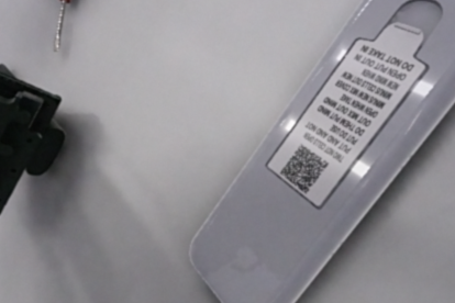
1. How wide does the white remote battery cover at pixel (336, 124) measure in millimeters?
24
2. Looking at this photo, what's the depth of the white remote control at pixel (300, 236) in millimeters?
83
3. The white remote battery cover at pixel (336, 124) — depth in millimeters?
84
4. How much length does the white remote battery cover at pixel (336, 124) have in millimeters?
63
